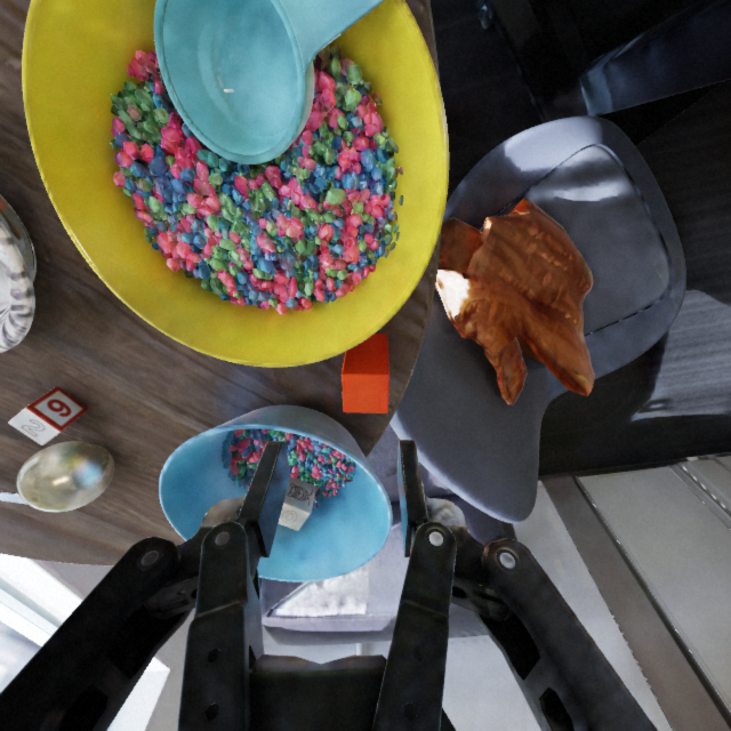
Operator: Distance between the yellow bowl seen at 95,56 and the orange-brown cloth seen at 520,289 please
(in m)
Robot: About 0.747 metres.
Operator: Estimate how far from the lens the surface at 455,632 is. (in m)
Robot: Around 1.102 metres.
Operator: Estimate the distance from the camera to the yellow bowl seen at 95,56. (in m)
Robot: 0.137 metres or so.
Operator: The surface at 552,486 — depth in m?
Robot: About 1.671 metres.
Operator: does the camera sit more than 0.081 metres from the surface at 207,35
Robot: yes
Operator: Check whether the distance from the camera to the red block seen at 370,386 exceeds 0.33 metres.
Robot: no
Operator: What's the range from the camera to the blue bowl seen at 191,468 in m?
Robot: The camera is 0.262 metres from the blue bowl seen at 191,468.
